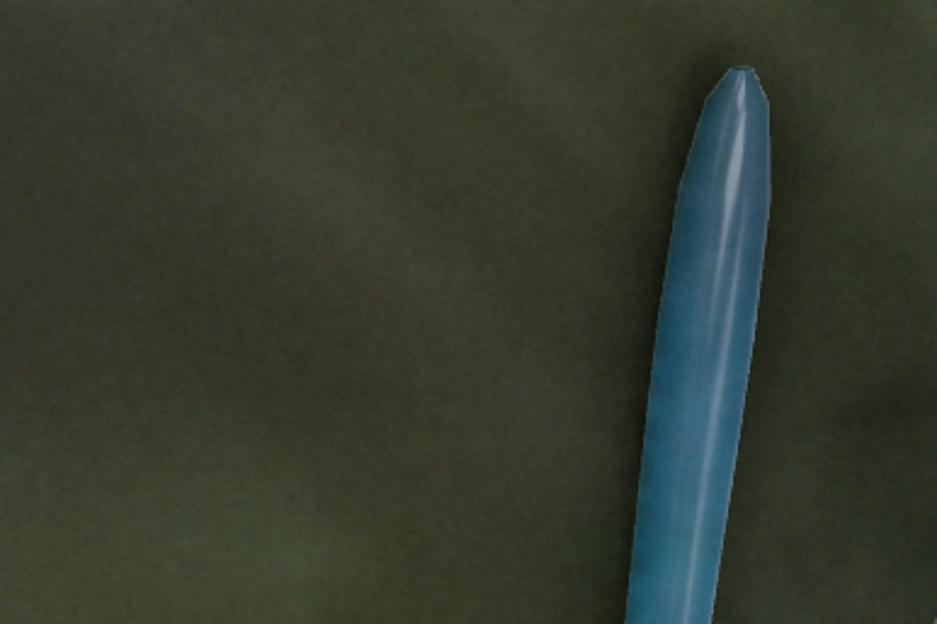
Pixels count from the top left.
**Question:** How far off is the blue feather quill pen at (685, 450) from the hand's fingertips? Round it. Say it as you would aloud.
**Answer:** three centimetres

